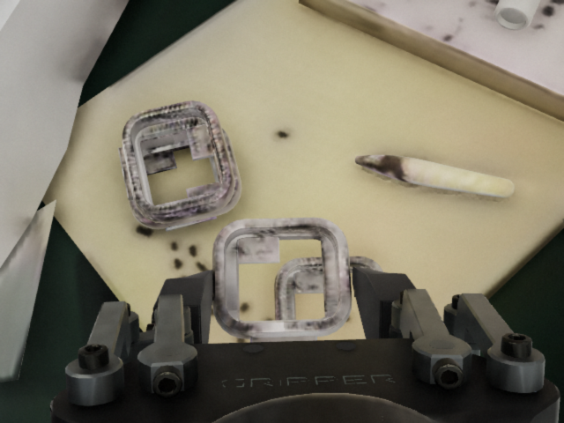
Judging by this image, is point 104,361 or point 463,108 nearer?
point 104,361

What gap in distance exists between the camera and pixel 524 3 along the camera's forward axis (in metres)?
0.290

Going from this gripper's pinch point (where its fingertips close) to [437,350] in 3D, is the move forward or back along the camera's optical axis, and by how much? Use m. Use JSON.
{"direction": "back", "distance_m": 0.114}

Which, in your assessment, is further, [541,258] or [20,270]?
[541,258]

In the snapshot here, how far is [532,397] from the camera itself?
114mm

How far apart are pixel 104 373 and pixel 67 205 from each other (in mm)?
200

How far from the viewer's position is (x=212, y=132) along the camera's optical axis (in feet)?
0.888

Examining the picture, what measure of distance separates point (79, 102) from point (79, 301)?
9.8cm

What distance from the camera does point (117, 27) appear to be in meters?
0.326

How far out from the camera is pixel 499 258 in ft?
0.968

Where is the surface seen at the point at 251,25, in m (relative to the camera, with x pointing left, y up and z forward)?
(0.016, 0.095, 0.326)

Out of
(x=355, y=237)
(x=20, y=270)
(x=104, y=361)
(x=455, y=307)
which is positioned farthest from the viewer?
(x=355, y=237)

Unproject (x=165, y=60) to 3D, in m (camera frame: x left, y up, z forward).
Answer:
(0.058, 0.076, 0.319)

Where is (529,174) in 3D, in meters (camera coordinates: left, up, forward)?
(-0.119, 0.018, 0.307)

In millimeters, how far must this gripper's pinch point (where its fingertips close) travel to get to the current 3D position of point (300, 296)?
57

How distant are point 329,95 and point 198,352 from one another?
0.205m

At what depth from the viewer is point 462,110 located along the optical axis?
31.6cm

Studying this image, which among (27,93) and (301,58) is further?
(301,58)

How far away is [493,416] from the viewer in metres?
0.108

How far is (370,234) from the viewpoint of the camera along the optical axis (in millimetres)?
296

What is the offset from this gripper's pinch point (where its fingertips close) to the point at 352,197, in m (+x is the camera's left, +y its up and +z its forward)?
(-0.033, 0.030, 0.068)

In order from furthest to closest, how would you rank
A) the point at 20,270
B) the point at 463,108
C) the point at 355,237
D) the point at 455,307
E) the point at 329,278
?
the point at 463,108, the point at 355,237, the point at 20,270, the point at 329,278, the point at 455,307

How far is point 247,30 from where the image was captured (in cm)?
32.5

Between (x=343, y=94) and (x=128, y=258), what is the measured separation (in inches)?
5.14

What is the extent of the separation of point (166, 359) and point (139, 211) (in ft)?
0.514

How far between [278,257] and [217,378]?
0.115 meters

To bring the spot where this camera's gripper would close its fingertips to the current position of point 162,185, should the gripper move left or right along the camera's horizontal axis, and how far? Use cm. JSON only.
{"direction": "left", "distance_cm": 5.6}
